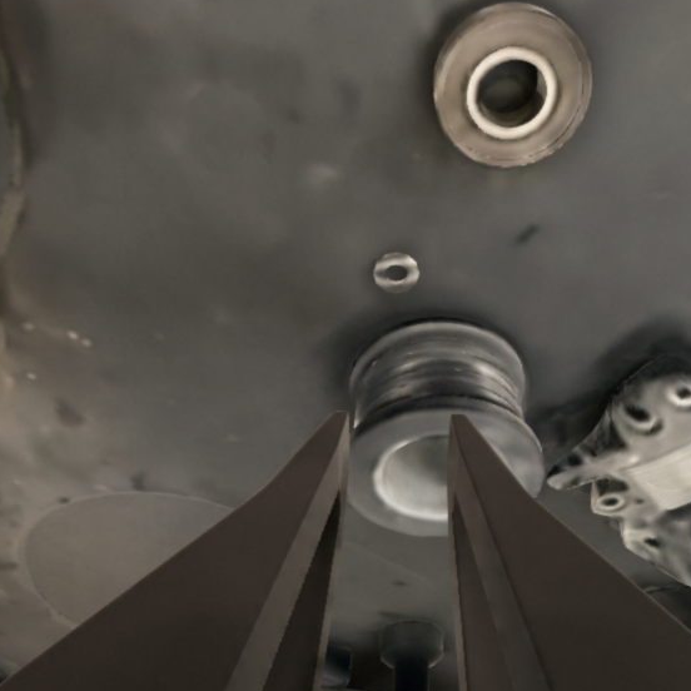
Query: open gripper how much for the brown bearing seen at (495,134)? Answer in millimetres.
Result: Approximately 35 mm
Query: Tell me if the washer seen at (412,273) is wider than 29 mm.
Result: No
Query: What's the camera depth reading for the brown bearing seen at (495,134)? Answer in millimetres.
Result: Approximately 128 mm
